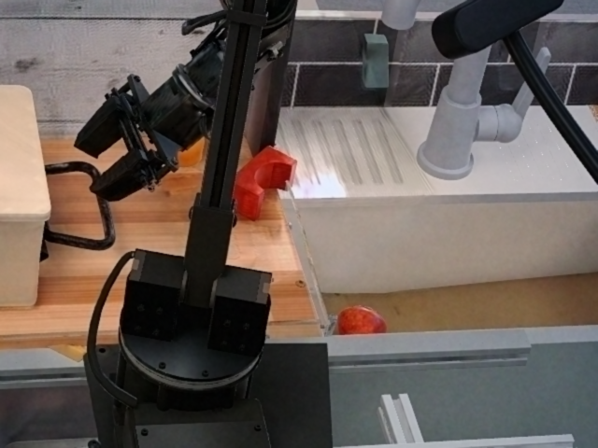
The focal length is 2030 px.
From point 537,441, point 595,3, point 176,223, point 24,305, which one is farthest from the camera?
point 595,3

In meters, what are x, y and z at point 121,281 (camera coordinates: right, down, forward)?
(-0.137, 0.045, 1.576)

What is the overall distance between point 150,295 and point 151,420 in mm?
85

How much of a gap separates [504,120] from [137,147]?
355 mm

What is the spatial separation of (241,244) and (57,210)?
0.491 feet

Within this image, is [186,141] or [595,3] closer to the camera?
[186,141]

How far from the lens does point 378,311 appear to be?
176.4cm

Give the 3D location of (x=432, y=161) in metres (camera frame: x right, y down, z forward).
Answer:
(0.114, -0.053, 1.734)

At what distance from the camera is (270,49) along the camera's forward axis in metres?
1.487

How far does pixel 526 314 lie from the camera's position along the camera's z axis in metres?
1.774

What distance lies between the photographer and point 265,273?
51.45 inches

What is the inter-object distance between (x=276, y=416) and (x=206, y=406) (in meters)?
0.097

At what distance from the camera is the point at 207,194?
4.196ft

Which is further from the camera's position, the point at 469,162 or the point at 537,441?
the point at 469,162

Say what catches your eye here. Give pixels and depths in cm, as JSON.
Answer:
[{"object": "tap lever", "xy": [509, 122], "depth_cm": 172.1}]

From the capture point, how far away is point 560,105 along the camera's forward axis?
1.192m

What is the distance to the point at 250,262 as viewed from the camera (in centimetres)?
161.6

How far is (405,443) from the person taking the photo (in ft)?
4.631
